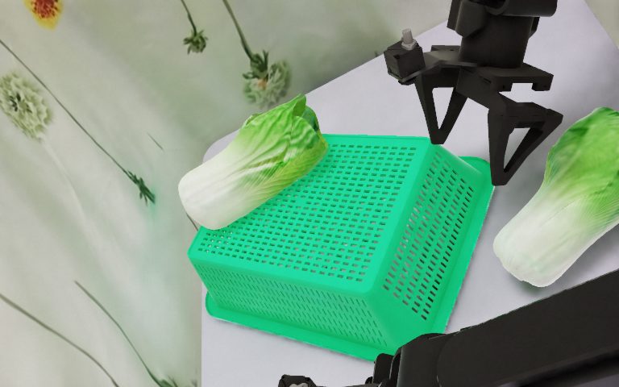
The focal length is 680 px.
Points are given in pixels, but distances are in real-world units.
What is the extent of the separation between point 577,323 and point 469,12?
31.6 cm

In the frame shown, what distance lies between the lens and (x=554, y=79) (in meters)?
0.82

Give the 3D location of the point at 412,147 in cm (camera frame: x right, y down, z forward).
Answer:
(11.1, -4.9, 73.7)

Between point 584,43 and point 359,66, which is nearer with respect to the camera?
point 584,43

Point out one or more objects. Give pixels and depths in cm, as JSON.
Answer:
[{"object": "green plastic basket", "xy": [268, 293], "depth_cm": 77.2}]

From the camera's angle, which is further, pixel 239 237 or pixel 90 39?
pixel 90 39

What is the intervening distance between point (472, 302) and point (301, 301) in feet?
0.59

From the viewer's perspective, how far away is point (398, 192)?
27.98 inches

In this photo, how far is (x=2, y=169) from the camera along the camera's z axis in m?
0.63

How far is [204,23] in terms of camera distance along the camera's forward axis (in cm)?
96.2

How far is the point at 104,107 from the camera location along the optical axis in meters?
0.90

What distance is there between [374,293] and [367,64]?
1.513 ft

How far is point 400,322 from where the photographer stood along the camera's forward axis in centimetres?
68.2

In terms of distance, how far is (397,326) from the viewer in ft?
2.24

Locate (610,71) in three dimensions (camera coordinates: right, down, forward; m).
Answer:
(0.346, -0.140, 0.784)

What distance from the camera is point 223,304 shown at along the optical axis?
34.26 inches

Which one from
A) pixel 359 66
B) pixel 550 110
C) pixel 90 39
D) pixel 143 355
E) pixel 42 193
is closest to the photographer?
pixel 550 110

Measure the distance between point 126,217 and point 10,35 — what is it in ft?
0.82
